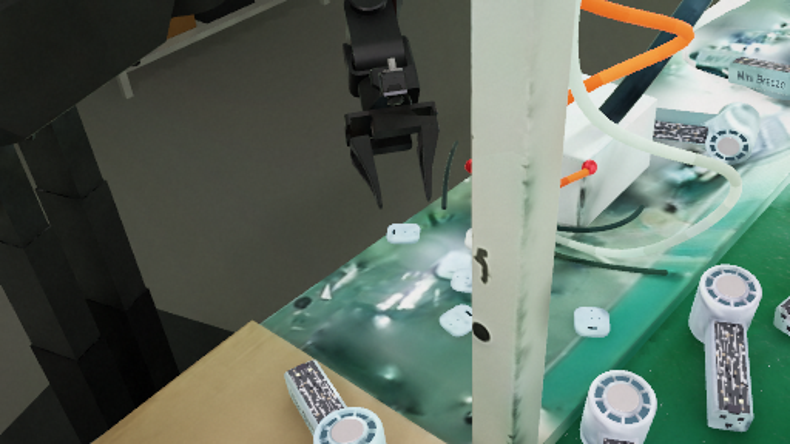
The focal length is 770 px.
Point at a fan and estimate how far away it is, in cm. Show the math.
Location: (727, 313)
Edges: (716, 428), (728, 265)
Size in the image = √((728 - 716)² + (428 - 265)²) = 163 px
Real size ≈ 15.0 cm
Depth = focal length · real size / size in the image = 770 · 15.0 / 163 = 70.9 cm
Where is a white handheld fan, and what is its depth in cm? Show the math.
Location: (614, 413)
Edges: (585, 407), (656, 407)
Size in the image = 656 - 585 = 71 px
Real size ≈ 5.4 cm
Depth = focal length · real size / size in the image = 770 · 5.4 / 71 = 58.6 cm
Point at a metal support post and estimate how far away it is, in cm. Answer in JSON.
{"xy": [519, 134], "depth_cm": 41.0}
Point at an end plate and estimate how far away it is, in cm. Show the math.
Location: (394, 236)
Edges: (387, 233), (419, 233)
Size in the image = 419 - 387 = 32 px
Real size ≈ 3.5 cm
Depth = focal length · real size / size in the image = 770 · 3.5 / 32 = 84.2 cm
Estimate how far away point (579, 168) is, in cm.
79.2
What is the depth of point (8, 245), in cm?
86.5
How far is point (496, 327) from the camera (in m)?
0.514
